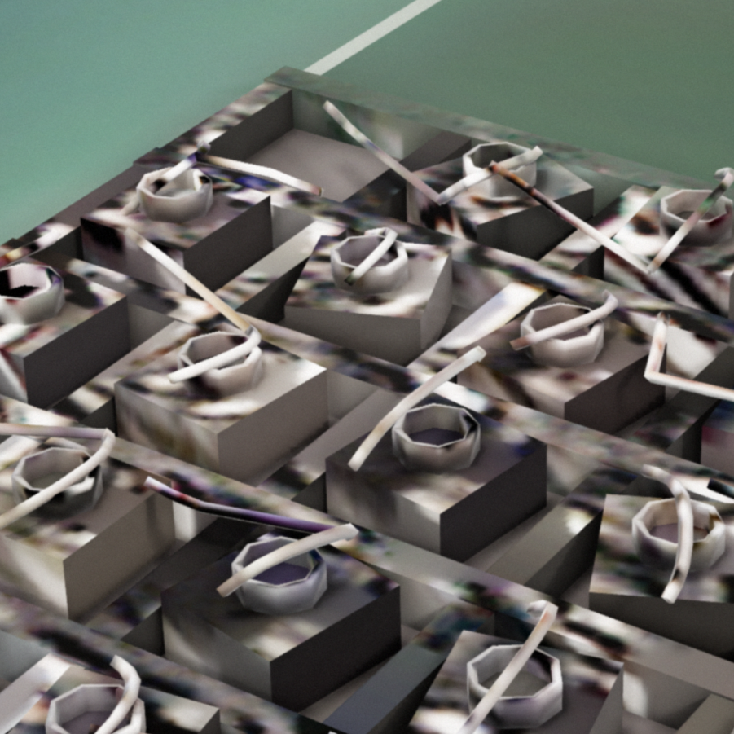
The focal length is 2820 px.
How far is point <733, 239> from where the picture was taken (centimetres)?
about 54.4 cm
what depth is point <318, 602> at
I need it in centimetres.
about 44.6 cm
Can you estimate how far point <63, 444> is from point <325, 512> (centimetres)?
about 4.7 cm
Let me know how far beyond point <325, 512> point <687, 185> sits along the viewing direction. I need it in centimetres.
about 8.1 cm
Tell me by how much point <79, 307> is farther from the camera than point <459, 583>. I need it in centimetres.
about 7.3 cm
What's the depth of point <63, 444> in this frame (centimetres)?
about 48.8 cm
If you measured straight from point <459, 583> to point <79, 307> with a ruler, what would you get (centimetres)?
about 11.0 cm
